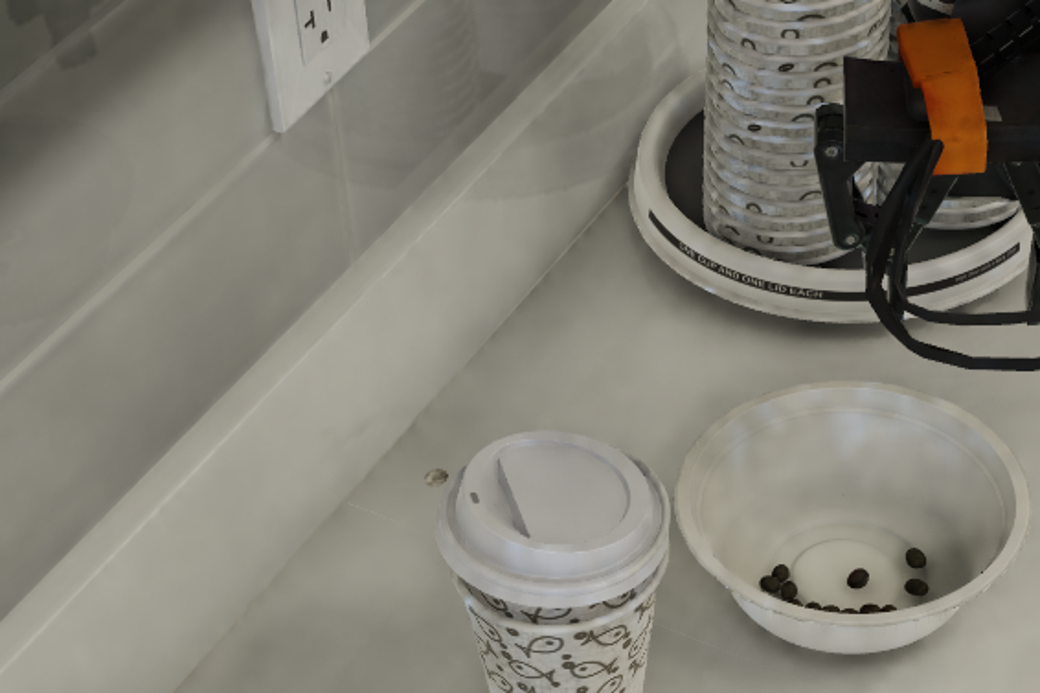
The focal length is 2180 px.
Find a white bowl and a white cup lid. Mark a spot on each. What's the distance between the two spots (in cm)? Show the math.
White bowl: pixel (835, 513), depth ≈ 102.7 cm
White cup lid: pixel (577, 510), depth ≈ 84.4 cm
Difference across the image ≈ 13.3 cm
Depth difference = 102.7 - 84.4 = 18.3 cm
Total distance = √(difference across the image² + depth difference²) = √(13.3² + 18.3²) = 22.6 cm
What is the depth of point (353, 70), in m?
0.972
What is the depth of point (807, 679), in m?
0.961
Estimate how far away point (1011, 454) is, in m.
0.971
